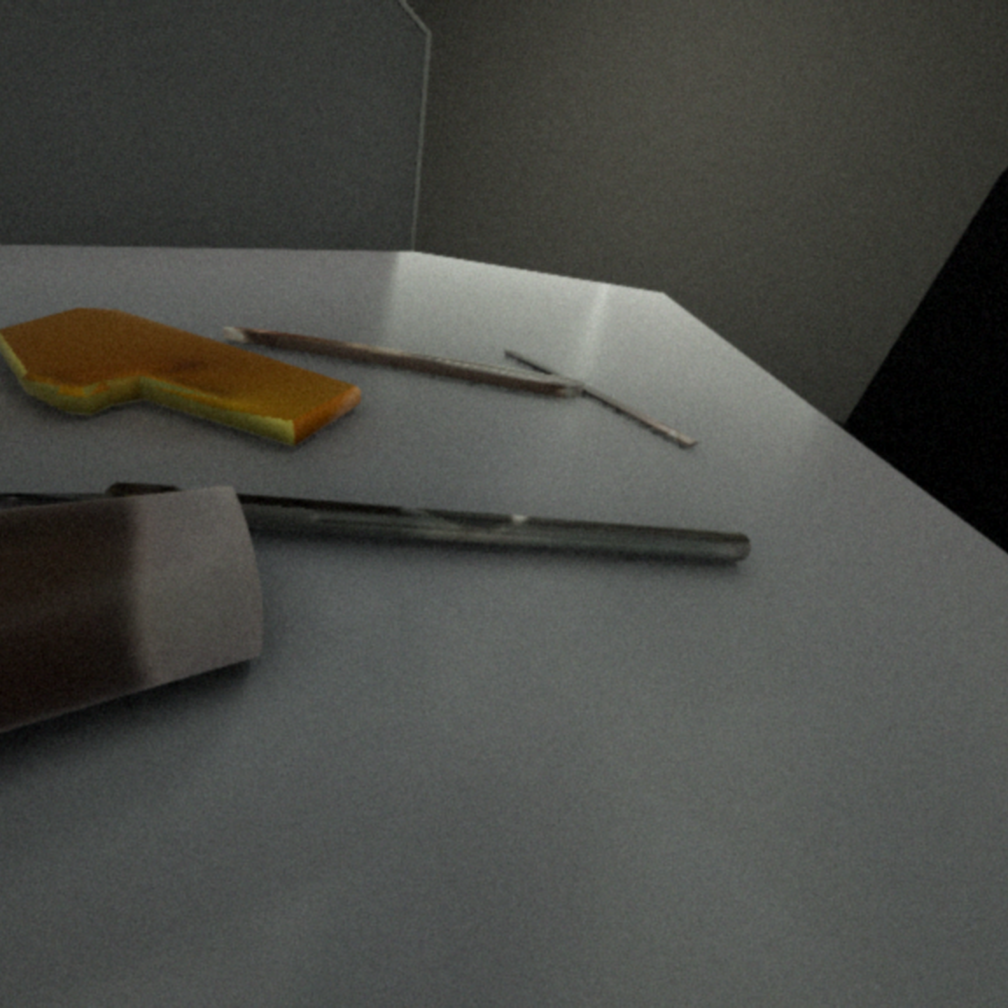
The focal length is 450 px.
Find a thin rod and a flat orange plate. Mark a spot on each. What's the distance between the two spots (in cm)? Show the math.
Thin rod: at (532, 382), depth ≈ 19.4 cm
Flat orange plate: at (291, 405), depth ≈ 12.8 cm
Gap across the image ≈ 8.5 cm
Depth gap = 19.4 − 12.8 = 6.6 cm
Straight-line distance = √(gap across the image² + depth gap²) = √(8.5² + 6.6²) = 10.8 cm
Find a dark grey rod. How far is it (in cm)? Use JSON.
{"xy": [504, 532], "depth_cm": 9.2}
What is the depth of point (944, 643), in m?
0.089
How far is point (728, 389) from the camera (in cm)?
25.8
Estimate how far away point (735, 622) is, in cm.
8.6
